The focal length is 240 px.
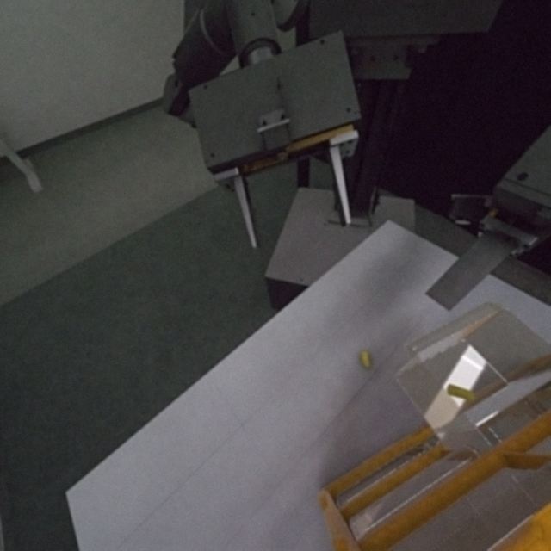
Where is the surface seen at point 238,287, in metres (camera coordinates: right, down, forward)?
(-0.203, 0.063, 1.292)

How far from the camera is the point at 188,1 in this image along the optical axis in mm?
453

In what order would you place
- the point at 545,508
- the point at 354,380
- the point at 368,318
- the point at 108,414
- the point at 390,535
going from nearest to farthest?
the point at 545,508, the point at 390,535, the point at 354,380, the point at 368,318, the point at 108,414

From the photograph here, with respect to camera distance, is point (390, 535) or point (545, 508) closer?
point (545, 508)

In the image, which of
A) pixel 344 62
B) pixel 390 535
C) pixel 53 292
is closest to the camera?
pixel 390 535

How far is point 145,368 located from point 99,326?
0.381 meters

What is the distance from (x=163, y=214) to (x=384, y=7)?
1647 mm

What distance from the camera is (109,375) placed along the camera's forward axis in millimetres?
1077

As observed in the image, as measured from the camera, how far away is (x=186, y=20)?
0.460 meters

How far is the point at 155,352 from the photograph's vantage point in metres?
1.121

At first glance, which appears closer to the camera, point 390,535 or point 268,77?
point 390,535

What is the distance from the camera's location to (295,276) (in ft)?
2.974

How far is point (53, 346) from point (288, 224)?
1.306 metres

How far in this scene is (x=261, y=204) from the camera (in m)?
1.672

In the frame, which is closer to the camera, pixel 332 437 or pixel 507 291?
pixel 332 437

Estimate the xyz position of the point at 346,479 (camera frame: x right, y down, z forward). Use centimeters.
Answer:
(9.4, 26.9, 31.5)

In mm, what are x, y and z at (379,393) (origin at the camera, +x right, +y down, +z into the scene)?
(170, 193, 389)

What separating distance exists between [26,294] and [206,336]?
1164 millimetres

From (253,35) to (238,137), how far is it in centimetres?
9.5

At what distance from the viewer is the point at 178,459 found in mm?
362

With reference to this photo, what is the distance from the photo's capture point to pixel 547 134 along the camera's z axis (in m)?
0.147

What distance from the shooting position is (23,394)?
106.2cm

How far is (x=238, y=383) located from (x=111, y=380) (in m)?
0.972
